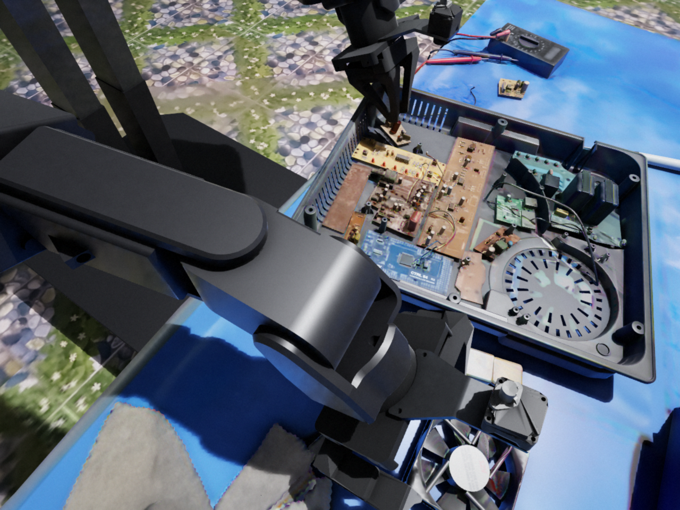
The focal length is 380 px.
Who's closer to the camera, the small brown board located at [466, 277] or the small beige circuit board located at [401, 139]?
the small brown board
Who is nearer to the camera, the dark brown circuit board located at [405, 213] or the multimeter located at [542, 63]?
the dark brown circuit board
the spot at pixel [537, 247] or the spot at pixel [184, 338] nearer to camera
the spot at pixel [184, 338]
